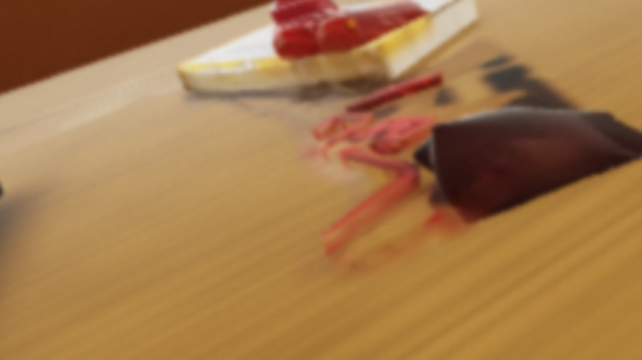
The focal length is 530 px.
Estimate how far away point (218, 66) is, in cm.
75.2
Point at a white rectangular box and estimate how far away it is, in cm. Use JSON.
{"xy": [418, 37], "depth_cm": 63.3}
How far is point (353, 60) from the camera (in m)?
0.590
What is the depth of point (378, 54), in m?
0.576
